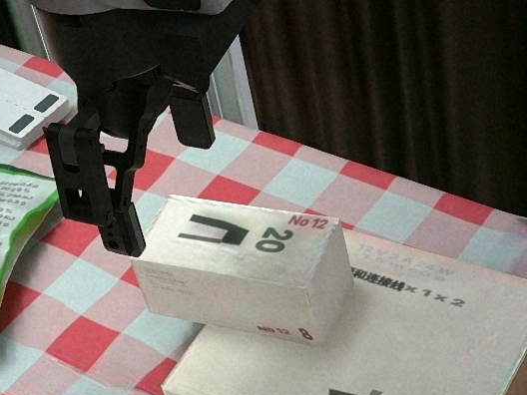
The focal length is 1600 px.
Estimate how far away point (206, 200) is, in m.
1.02
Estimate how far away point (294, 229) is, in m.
0.98
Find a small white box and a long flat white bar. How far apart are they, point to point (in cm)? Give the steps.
Small white box: at (216, 265), depth ≈ 98.2 cm
Long flat white bar: at (11, 120), depth ≈ 125.4 cm
Difference across the image ≈ 19.3 cm
Depth difference = 125.4 - 98.2 = 27.2 cm
Total distance = √(difference across the image² + depth difference²) = √(19.3² + 27.2²) = 33.4 cm
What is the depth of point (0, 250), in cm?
111.7
